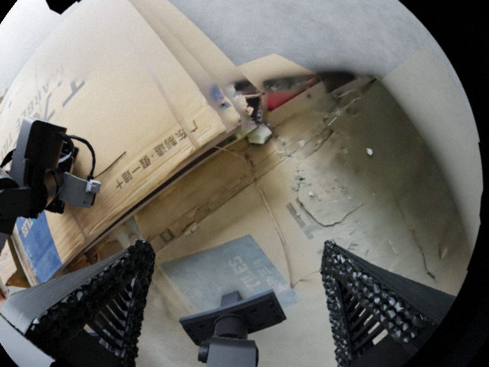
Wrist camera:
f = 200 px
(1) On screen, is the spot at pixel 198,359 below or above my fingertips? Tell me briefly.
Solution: In the camera image, the spot at pixel 198,359 is below the fingertips.
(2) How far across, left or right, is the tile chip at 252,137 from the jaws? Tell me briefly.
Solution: Roughly 27 mm right.
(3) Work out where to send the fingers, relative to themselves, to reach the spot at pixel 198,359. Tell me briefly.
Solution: Travel 62 mm left, 248 mm down and 8 mm forward.
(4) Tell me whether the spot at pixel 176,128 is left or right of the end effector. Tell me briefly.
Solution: From what I can see, left.
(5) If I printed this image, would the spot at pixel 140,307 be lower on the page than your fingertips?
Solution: Yes.
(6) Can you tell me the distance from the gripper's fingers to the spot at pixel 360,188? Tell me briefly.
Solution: The gap is 450 mm.
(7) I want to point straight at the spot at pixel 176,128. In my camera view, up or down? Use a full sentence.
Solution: Shift up, then it points at the spot at pixel 176,128.
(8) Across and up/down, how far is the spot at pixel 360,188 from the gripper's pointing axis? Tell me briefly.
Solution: It's 295 mm right and 123 mm down.
